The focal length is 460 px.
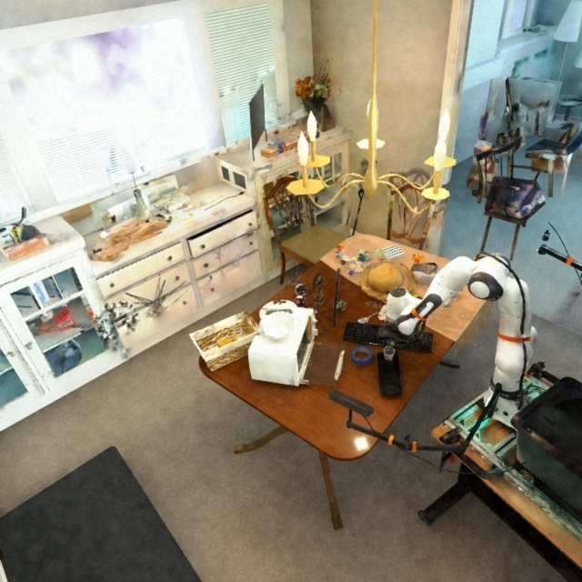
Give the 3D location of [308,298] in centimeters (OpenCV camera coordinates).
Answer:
(10.3, 4.5, 268.6)

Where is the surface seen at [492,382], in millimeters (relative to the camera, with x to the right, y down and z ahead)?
(834, 378, 1917)

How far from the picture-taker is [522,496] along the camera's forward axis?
170.7 centimetres

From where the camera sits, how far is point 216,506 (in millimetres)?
2533

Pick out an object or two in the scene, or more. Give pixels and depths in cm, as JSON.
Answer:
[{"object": "storage bin", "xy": [557, 478], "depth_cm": 165.4}, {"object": "white bowl", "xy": [275, 326], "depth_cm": 220.9}, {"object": "black rectangular tray", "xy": [390, 386], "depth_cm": 210.5}, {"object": "white mini oven", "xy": [303, 361], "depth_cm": 224.0}, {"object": "straw hat", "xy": [382, 282], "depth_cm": 258.3}, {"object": "wicker basket", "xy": [200, 338], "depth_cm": 234.8}]

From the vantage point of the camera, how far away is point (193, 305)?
3701mm

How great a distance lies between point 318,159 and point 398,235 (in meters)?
1.975

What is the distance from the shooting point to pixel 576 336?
333.0cm

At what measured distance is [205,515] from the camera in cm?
250.2

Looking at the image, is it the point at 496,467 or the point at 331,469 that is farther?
the point at 331,469

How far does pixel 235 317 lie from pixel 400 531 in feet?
4.505

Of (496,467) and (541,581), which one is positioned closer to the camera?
(496,467)

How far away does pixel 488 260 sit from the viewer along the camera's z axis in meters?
1.695

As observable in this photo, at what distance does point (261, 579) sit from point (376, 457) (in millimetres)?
892

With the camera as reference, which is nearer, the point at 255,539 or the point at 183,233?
the point at 255,539

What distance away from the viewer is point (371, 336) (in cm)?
236.8

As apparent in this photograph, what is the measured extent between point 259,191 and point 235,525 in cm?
236.5

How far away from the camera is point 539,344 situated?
329.5cm
